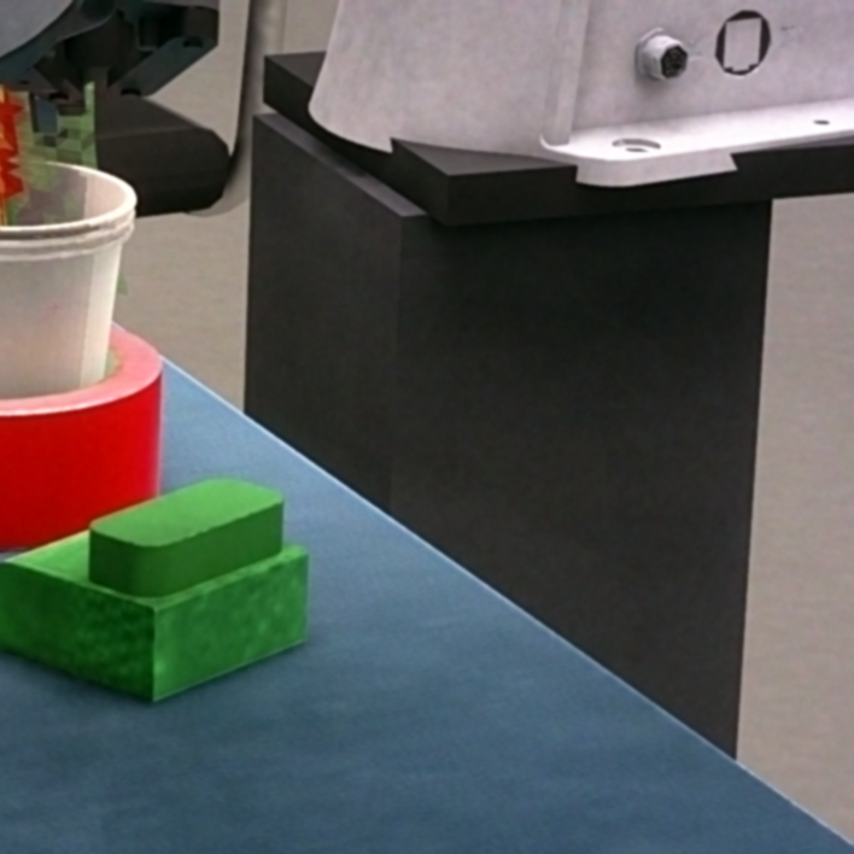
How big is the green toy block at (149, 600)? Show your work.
True span: about 7.9 cm
Edge pixels: (14, 654), (291, 544)
Span in the image = sqrt((291 - 14)^2 + (654 - 544)^2) = 298 px
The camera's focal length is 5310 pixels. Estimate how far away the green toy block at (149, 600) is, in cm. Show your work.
Depth = focal length * true span / span in the image = 5310 * 7.9 / 298 = 140.8 cm
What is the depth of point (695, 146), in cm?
181.3
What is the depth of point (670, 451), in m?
1.867
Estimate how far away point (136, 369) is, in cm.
149.3
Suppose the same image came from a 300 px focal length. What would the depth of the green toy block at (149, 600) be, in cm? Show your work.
Depth = focal length * true span / span in the image = 300 * 7.9 / 298 = 8.0 cm
